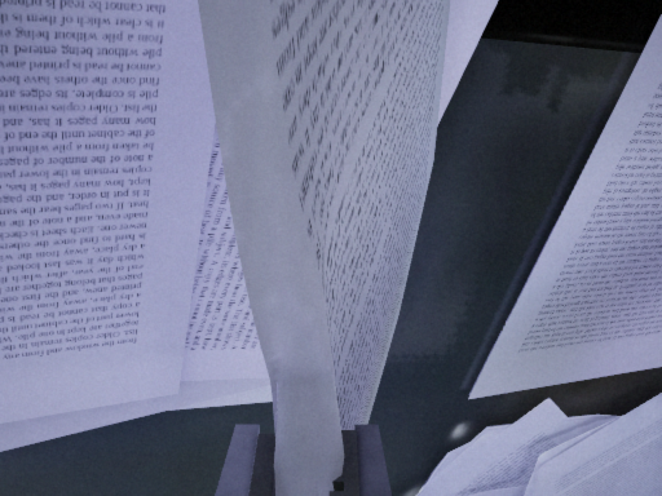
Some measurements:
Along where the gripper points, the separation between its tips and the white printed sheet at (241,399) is 0.230 m.
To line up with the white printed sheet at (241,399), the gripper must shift left.
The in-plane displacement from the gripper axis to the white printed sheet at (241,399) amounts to 0.040 m to the left and 0.133 m down.
